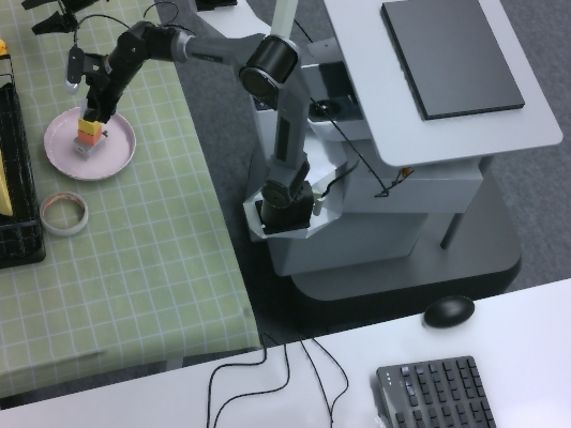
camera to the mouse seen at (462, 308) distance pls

1.79 m

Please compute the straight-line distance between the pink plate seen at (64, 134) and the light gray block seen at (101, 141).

0.09 m

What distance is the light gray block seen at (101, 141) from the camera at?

1.89 m

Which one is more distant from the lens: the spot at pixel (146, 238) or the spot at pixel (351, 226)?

The spot at pixel (351, 226)

